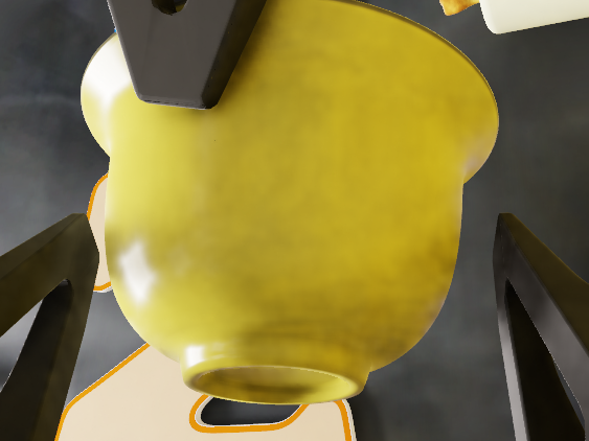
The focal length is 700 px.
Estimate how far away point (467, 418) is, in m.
0.600
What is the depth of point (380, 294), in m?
0.117
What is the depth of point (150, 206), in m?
0.116
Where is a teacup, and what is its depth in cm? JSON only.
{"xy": [214, 257], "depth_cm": 11.0}
